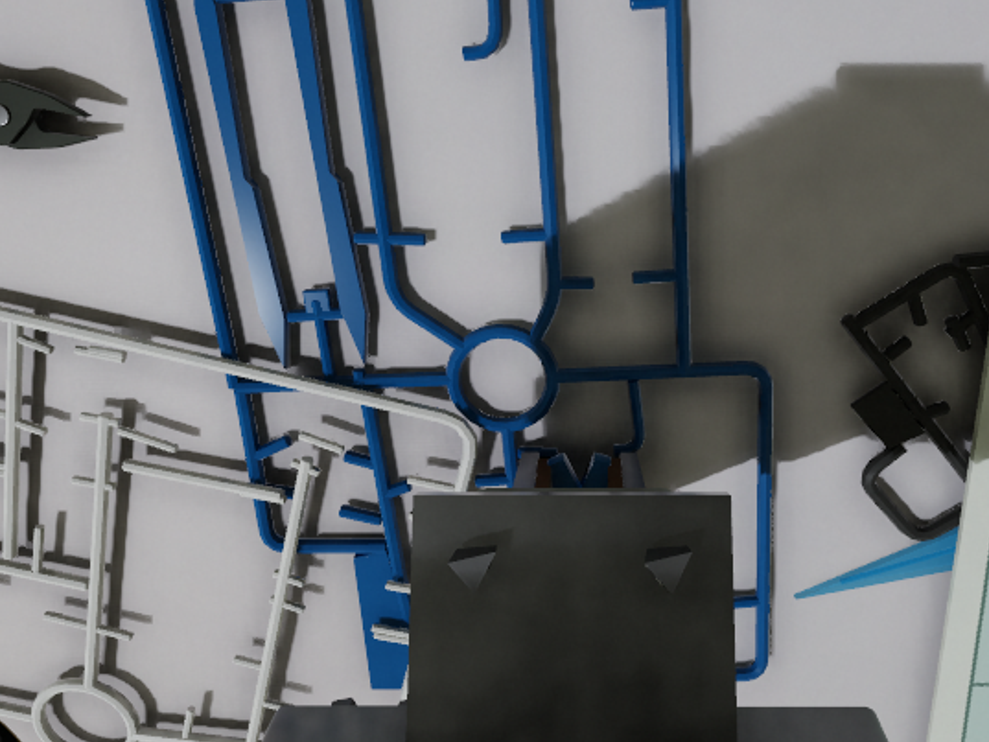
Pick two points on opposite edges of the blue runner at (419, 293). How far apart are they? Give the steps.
Actual size ~ 10.2 cm
Edges: (217, 333), (688, 242)
Size in pixels = sqrt((688 - 217)**2 + (333 - 242)**2) = 480 px
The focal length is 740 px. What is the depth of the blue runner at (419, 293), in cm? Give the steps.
Distance = focal length * actual size / size in pixels = 740 * 10.2 / 480 = 15.7 cm
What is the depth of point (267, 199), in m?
0.155
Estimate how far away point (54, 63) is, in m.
0.147
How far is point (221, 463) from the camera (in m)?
0.172
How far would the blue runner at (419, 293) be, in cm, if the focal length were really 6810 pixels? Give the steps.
Distance = focal length * actual size / size in pixels = 6810 * 10.2 / 480 = 144.7 cm
